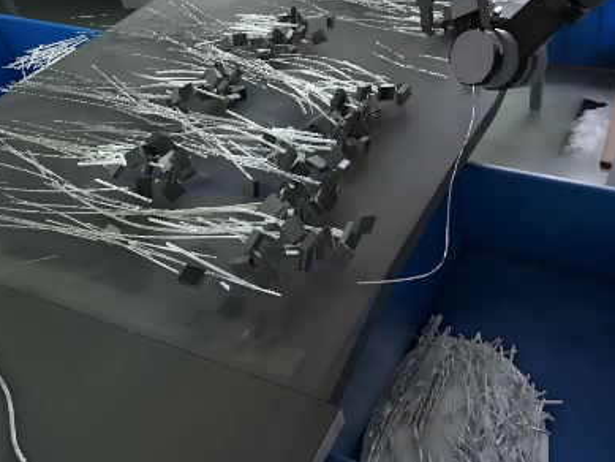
Which is closest to the camera between the loose white tubes located at (486, 458) and the surface at (535, 321)? Reply in plain English.
=> Of the loose white tubes located at (486, 458) and the surface at (535, 321), the one in front from the camera's view is the loose white tubes located at (486, 458).
how far between the surface at (535, 321) and the loose white tubes located at (486, 458)
Reply in plain English.
=> A straight line from the surface at (535, 321) to the loose white tubes located at (486, 458) would be 261 millimetres long.
From this vantage point, how far off is the surface at (272, 62)? Reply in plain English.
=> The camera depth at the surface at (272, 62) is 1220 millimetres.
From the surface at (244, 0), how far is the surface at (272, 62)? Reply in plain English.
=> Between the surface at (244, 0) and the surface at (272, 62), the distance is 375 millimetres.
Give the 3D distance separating the surface at (350, 296) and the surface at (479, 155). Reply in plain English.
=> The direct distance between the surface at (350, 296) and the surface at (479, 155) works out to 1541 millimetres.
Depth reading at the surface at (550, 119)? Reply in plain English.
=> From where the picture was taken, the surface at (550, 119) is about 2176 millimetres away.
